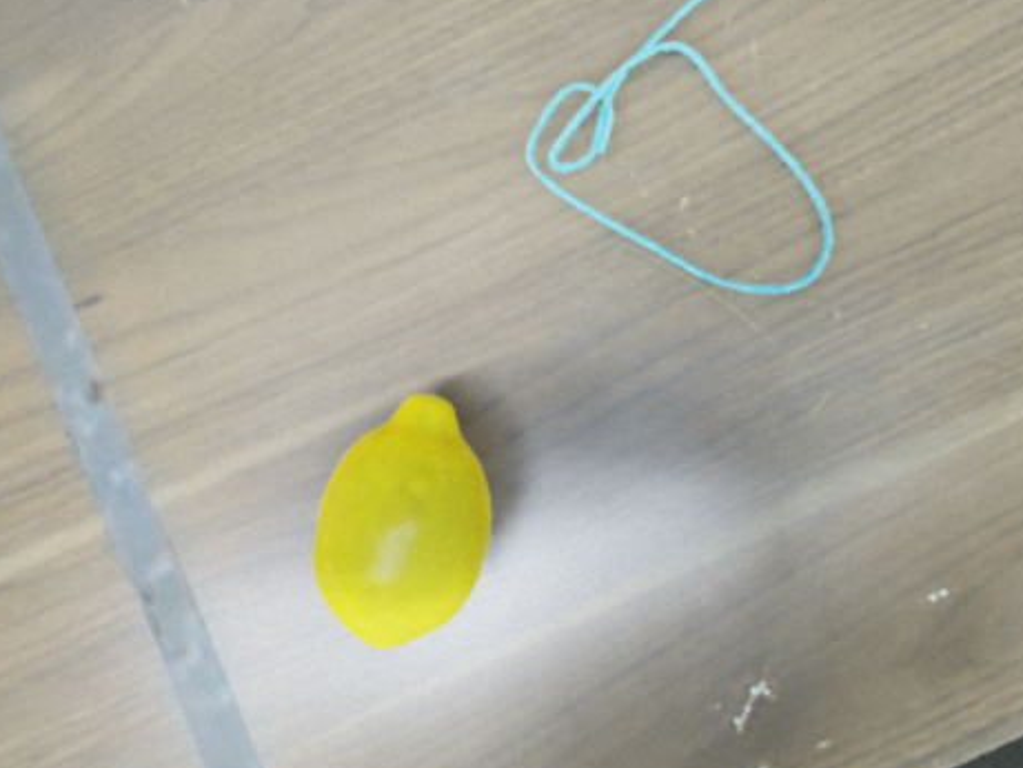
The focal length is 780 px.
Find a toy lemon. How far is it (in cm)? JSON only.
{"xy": [427, 480], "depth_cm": 25.0}
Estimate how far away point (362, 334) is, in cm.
30.7
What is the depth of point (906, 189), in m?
0.307
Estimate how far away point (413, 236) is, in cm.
30.8
